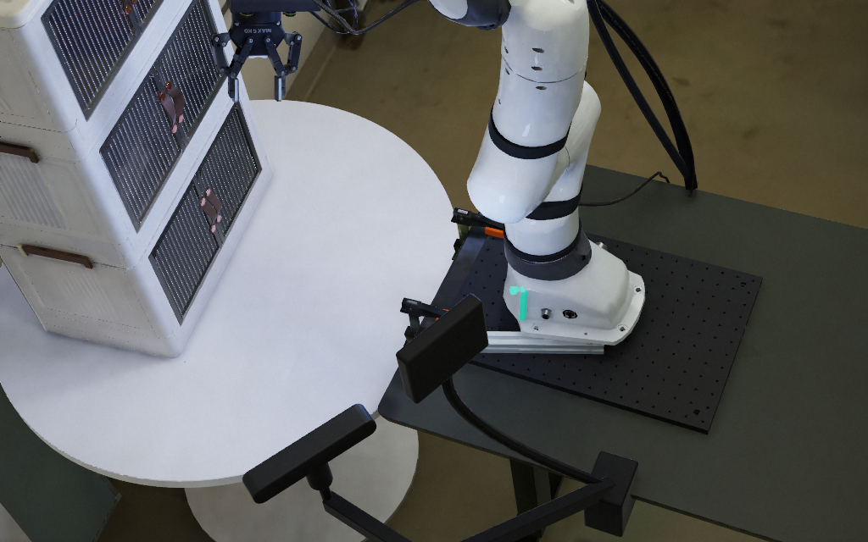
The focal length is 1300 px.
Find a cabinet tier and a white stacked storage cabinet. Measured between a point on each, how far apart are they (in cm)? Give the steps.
Cabinet tier: at (75, 211), depth ≈ 207.9 cm
White stacked storage cabinet: at (104, 295), depth ≈ 226.9 cm
Offset across the image ≈ 13.8 cm
Depth offset = 226.9 − 207.9 = 19.0 cm
Total distance = √(offset across the image² + depth offset²) = √(13.8² + 19.0²) = 23.5 cm
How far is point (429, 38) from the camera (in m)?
3.912
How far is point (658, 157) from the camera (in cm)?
351.0
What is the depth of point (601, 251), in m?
2.008
